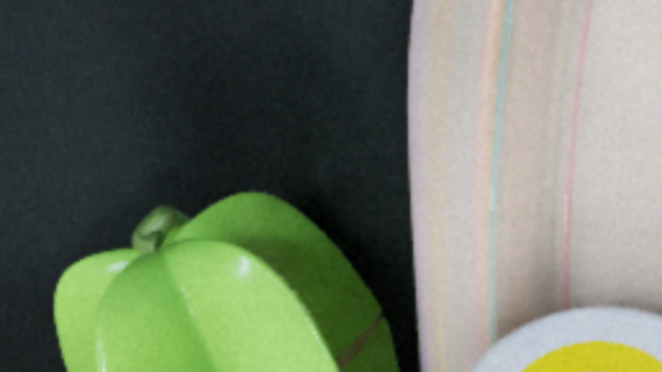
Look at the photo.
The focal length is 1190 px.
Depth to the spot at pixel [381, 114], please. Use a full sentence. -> The spot at pixel [381, 114] has a depth from the camera of 18.2 cm.
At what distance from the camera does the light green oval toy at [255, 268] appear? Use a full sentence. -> The distance from the camera to the light green oval toy at [255, 268] is 16.2 cm.
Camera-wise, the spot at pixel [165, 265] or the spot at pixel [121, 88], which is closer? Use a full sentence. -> Of the spot at pixel [165, 265] and the spot at pixel [121, 88], nearest the camera position is the spot at pixel [165, 265].
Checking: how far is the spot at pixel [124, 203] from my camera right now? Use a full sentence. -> By my estimate, the spot at pixel [124, 203] is 21.3 cm from the camera.
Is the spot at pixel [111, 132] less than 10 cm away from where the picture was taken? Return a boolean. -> false
